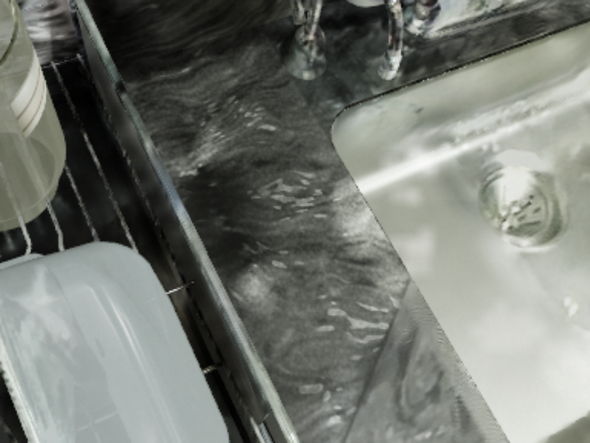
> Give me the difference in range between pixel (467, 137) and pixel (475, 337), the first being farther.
approx. 10.7 cm
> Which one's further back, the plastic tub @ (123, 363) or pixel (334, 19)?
pixel (334, 19)
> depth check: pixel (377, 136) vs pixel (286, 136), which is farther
pixel (377, 136)
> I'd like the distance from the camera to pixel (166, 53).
approx. 63.7 cm
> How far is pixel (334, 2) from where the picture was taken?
approx. 69.7 cm
